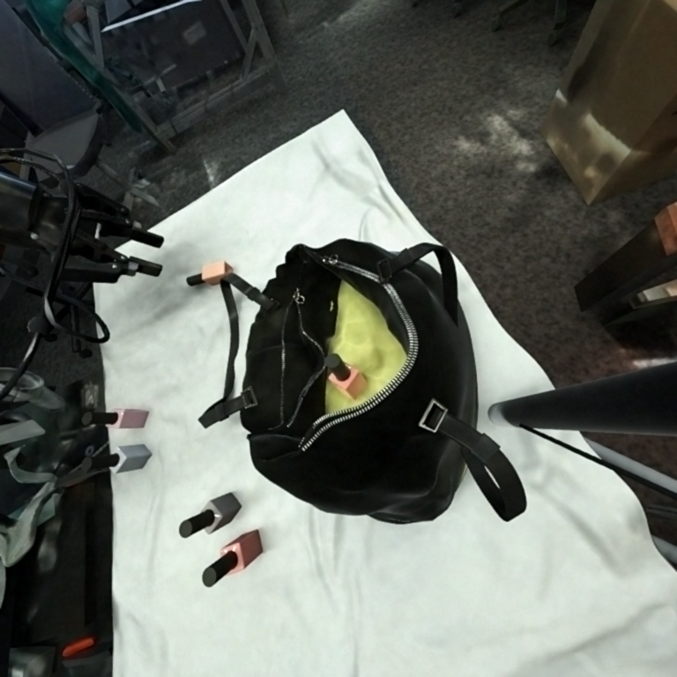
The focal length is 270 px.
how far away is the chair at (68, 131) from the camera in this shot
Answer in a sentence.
From where the picture was taken, the chair at (68, 131) is about 146.9 cm away.
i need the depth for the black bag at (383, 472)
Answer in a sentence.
Relative to the camera, the black bag at (383, 472) sits at a depth of 20.3 cm.
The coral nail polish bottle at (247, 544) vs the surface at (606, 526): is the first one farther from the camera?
Yes
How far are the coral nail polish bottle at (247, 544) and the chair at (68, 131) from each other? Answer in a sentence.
The vector from the coral nail polish bottle at (247, 544) to the chair at (68, 131) has a length of 226.2 cm.
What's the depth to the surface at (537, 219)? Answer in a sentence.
In camera coordinates, the surface at (537, 219) has a depth of 119.3 cm.
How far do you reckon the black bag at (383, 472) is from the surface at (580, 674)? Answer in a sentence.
The distance separating the black bag at (383, 472) and the surface at (580, 674) is roughly 27.7 cm.
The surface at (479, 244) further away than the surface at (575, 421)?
Yes
